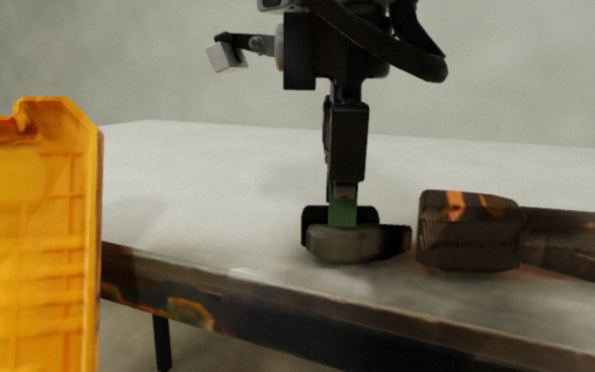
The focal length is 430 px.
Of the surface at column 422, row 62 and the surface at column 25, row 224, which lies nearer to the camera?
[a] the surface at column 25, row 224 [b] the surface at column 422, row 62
[b]
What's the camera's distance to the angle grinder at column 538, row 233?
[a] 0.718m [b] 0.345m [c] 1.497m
[b]
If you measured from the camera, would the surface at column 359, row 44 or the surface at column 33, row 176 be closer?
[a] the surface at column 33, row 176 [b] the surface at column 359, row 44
[b]
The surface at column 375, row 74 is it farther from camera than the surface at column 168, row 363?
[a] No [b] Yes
[a]
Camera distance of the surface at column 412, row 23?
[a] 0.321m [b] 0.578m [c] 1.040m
[a]
